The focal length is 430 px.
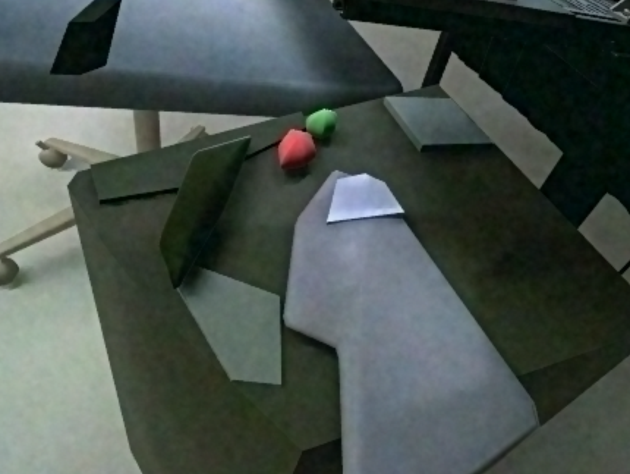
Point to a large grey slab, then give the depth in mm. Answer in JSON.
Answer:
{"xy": [405, 407], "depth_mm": 262}

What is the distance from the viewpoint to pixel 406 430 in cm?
25.4

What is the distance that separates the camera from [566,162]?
0.472 meters

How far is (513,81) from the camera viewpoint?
4.399 ft

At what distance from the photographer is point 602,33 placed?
27.5cm

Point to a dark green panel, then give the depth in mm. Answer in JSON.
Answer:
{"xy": [189, 216], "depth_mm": 326}

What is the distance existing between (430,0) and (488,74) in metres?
1.471

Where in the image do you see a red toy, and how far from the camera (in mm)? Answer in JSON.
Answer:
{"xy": [299, 141], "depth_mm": 415}

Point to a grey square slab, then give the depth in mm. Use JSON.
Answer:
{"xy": [419, 118], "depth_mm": 528}

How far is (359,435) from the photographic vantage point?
248 mm

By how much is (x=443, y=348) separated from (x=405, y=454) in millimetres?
73

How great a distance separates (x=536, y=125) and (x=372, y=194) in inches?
45.63

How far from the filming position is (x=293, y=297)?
12.07 inches

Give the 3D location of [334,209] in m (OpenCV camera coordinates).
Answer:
(0.020, -0.025, 0.363)

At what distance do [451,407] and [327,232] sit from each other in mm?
153

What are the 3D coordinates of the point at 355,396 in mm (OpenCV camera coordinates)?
(27, 91, 261)

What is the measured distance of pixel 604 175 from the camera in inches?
17.55

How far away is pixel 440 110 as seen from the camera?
1.815 ft
